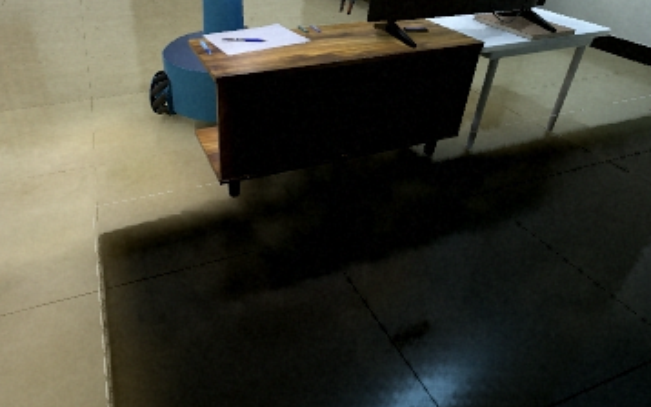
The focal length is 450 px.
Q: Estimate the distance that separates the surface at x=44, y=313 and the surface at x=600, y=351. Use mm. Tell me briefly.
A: They're about 1280mm apart.
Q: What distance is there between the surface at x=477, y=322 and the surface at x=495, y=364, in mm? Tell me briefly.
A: Approximately 106mm.
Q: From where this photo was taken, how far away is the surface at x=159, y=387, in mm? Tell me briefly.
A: I'd estimate 934mm.
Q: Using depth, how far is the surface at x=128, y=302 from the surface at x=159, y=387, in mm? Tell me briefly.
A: My estimate is 243mm.
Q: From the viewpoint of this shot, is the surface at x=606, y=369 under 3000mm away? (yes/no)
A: yes
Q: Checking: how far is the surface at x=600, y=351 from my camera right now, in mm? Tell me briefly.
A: About 1164mm.
